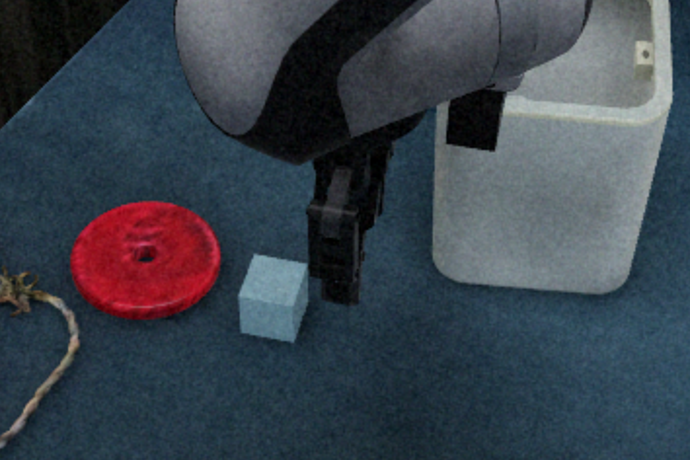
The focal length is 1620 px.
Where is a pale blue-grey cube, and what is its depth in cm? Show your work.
Pixel: (273, 283)
Edge pixels: (266, 336), (280, 259)
Size in pixels = sqrt((280 - 266)**2 + (336 - 259)**2) = 78 px
True size ~ 5.0 cm
Distance from the camera = focal length * true size / size in pixels = 1620 * 5.0 / 78 = 103.8 cm
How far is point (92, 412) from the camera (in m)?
0.983
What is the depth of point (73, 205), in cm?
109.6
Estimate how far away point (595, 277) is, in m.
1.063
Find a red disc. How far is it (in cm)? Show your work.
Pixel: (100, 252)
Edge pixels: (70, 260), (220, 260)
Size in pixels = 220 - 70 = 150 px
True size ~ 9.6 cm
Distance from the camera = focal length * true size / size in pixels = 1620 * 9.6 / 150 = 103.7 cm
